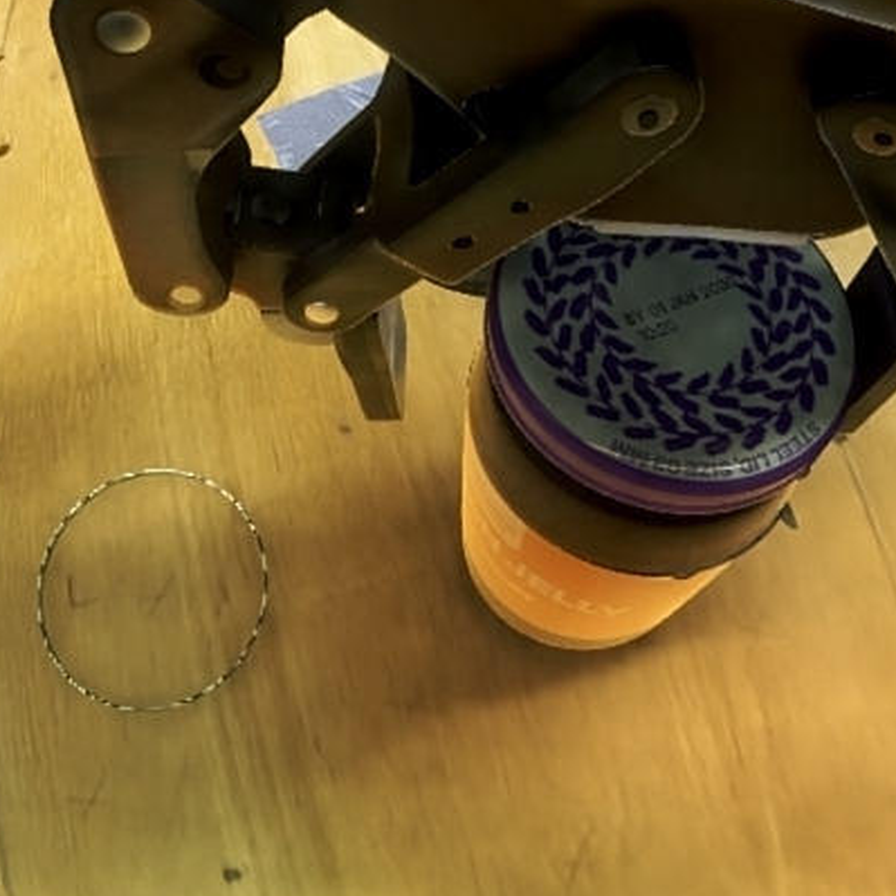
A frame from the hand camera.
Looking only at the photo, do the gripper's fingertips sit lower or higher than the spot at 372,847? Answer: In the photo, the gripper's fingertips appear higher than the spot at 372,847.
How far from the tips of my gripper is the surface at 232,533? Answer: From the end effector fingertips to the surface at 232,533 it is 134mm.
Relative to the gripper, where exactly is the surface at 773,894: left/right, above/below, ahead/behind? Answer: The TCP reaches the surface at 773,894 after a tool-frame translation of 63mm to the right, 114mm down and 87mm forward.
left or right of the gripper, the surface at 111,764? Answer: For alignment with the surface at 111,764, the direction of travel is left.
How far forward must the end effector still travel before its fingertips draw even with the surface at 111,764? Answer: The fingertips would draw even with the surface at 111,764 after a forward move of 88mm.
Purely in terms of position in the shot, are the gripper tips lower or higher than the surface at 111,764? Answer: In the shot, the gripper tips appear higher than the surface at 111,764.
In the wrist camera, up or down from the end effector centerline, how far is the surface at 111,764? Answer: From the hand camera's perspective, the surface at 111,764 is offset from the gripper centerline by 73mm down.
